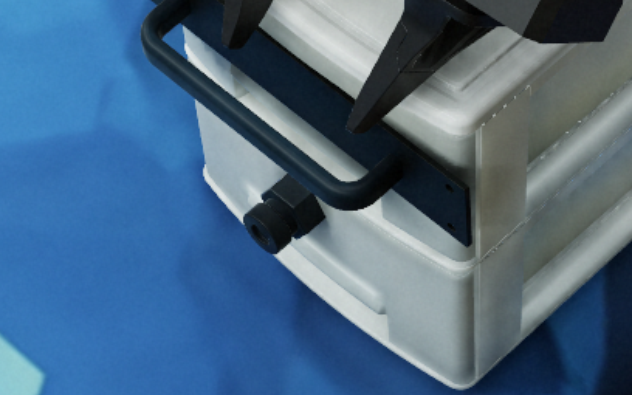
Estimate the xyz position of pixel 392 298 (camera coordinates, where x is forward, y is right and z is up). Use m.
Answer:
(1.069, 0.033, -0.043)

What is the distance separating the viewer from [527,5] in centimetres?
86.1

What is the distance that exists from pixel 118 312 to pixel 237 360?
0.06m

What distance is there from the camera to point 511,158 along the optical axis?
978mm

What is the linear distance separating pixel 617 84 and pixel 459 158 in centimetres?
12.8

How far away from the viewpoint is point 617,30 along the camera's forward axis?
1013mm

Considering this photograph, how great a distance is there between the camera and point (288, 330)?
3.663ft

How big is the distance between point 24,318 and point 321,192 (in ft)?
0.71

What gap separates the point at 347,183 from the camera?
37.80 inches

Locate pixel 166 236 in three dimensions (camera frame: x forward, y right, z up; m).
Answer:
(1.148, -0.069, -0.018)

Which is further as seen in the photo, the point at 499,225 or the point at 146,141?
the point at 146,141

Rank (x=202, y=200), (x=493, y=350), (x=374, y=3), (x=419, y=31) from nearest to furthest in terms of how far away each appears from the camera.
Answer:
(x=419, y=31)
(x=374, y=3)
(x=493, y=350)
(x=202, y=200)

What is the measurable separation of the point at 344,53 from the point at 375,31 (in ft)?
0.05

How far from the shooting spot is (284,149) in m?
0.97

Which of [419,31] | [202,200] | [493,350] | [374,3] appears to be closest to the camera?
[419,31]

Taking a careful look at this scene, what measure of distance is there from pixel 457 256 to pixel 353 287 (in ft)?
0.30

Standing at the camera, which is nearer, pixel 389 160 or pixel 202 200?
pixel 389 160

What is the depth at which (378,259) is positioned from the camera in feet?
3.45

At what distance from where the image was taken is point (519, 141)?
97.3 centimetres

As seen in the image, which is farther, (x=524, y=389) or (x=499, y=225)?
(x=524, y=389)

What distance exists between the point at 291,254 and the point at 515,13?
0.29m

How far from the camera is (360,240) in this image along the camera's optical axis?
1.05m

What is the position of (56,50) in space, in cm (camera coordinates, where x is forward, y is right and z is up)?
(121.2, -12.6, 7.1)
